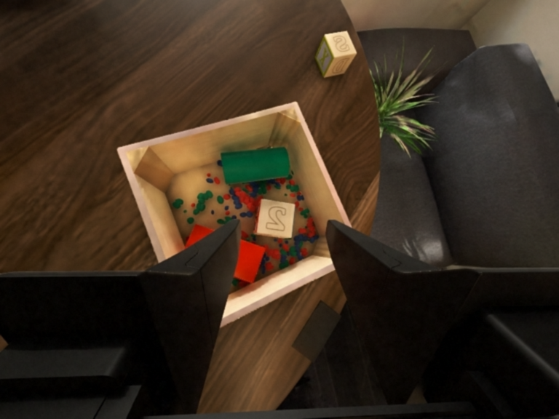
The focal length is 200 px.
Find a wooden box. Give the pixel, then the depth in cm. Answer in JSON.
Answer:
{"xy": [183, 160], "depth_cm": 17.2}

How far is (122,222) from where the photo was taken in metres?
0.181

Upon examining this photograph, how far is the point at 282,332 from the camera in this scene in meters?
0.193

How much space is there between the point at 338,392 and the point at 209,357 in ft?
5.127

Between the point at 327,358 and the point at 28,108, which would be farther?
the point at 327,358

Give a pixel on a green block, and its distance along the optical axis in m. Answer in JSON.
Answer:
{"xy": [234, 172], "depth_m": 0.175}

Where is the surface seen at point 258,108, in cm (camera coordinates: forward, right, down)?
(22.3, -2.3, -11.1)

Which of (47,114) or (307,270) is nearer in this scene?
(307,270)

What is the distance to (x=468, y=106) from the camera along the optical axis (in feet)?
2.748

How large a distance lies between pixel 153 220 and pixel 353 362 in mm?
1534

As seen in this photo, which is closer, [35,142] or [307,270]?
[307,270]

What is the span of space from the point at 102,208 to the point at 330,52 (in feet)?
0.893

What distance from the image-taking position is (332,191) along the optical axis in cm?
15.7

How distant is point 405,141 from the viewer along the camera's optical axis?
0.873m

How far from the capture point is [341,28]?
263 mm

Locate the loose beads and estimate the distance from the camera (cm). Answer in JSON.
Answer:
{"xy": [250, 206], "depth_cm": 19.6}

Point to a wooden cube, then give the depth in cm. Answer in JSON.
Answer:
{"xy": [330, 63], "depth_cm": 22.5}

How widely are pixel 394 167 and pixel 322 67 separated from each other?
0.902m

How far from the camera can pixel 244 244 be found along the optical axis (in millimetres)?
164

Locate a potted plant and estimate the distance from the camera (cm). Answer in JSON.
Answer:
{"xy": [382, 117], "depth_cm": 87.5}

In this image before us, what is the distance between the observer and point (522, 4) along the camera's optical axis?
2.917 feet

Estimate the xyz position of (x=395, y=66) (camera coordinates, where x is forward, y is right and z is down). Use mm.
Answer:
(828, 472, -582)
